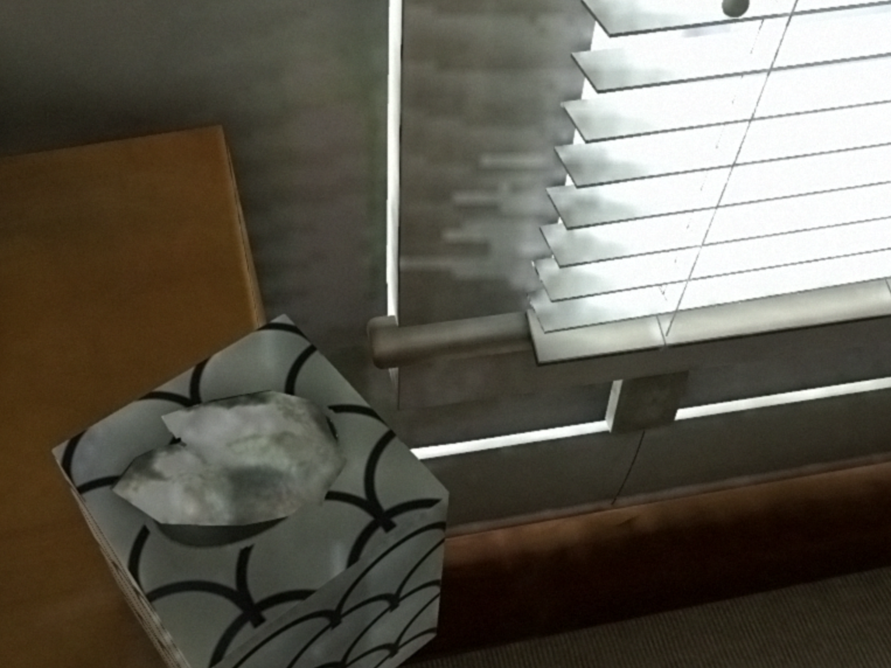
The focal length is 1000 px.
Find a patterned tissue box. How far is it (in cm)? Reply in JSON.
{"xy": [246, 633], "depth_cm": 33.2}
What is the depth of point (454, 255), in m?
0.84
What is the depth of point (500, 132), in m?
0.74
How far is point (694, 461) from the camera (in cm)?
132.4
